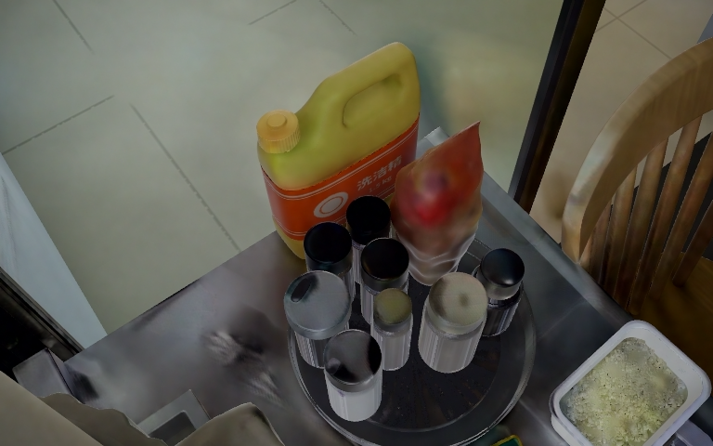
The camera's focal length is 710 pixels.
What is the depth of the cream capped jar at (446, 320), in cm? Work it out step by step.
True size ≈ 4.8 cm
Edge pixels: (422, 312), (481, 332)
Size in pixels = √((481 - 422)² + (332 - 312)²) = 62 px
Distance = focal length · true size / size in pixels = 710 · 4.8 / 62 = 55.0 cm
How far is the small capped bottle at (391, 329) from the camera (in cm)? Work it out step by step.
True size ≈ 3.2 cm
Edge pixels: (371, 329), (411, 329)
Size in pixels = 411 - 371 = 40 px
Distance = focal length · true size / size in pixels = 710 · 3.2 / 40 = 56.8 cm
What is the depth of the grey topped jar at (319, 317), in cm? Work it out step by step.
True size ≈ 4.8 cm
Edge pixels: (293, 328), (351, 305)
Size in pixels = √((351 - 293)² + (328 - 305)²) = 62 px
Distance = focal length · true size / size in pixels = 710 · 4.8 / 62 = 55.0 cm
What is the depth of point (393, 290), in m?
0.537
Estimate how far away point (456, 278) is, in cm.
54.2
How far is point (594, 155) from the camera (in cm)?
59.8
